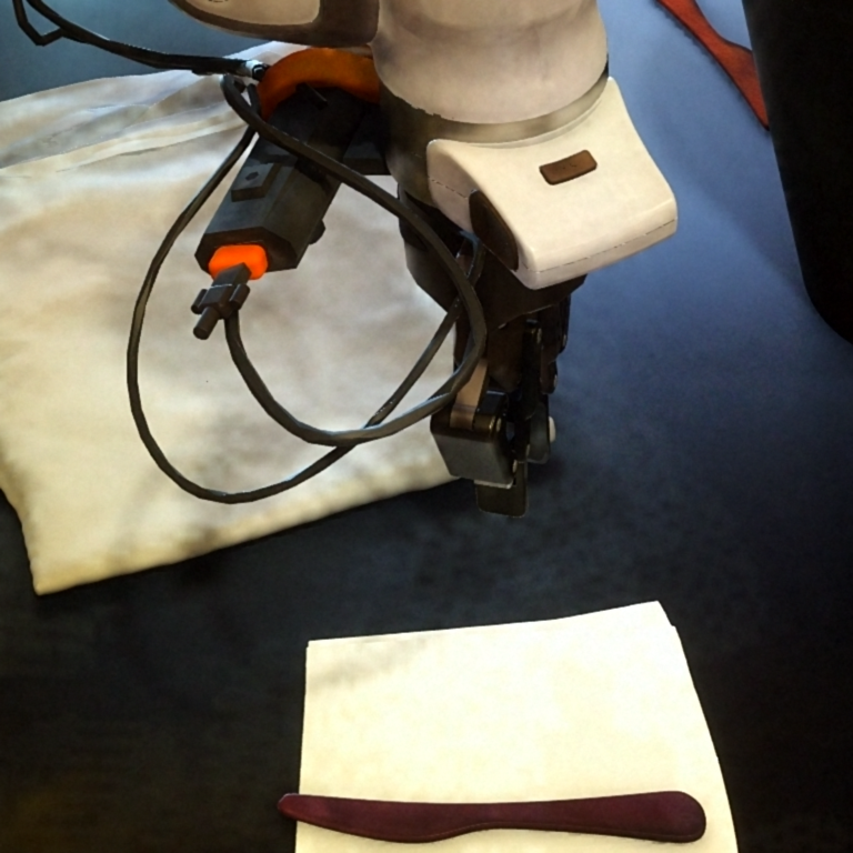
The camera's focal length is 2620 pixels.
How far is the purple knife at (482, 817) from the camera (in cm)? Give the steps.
True size ≈ 17.1 cm
Endpoints: (291, 818), (706, 816)
Size in the image = √((706 − 291)² + (818 − 816)²) = 415 px
Distance = focal length × true size / size in the image = 2620 × 17.1 / 415 = 108.0 cm
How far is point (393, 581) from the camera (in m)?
1.193
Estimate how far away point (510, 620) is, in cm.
117.2
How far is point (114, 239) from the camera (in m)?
1.363
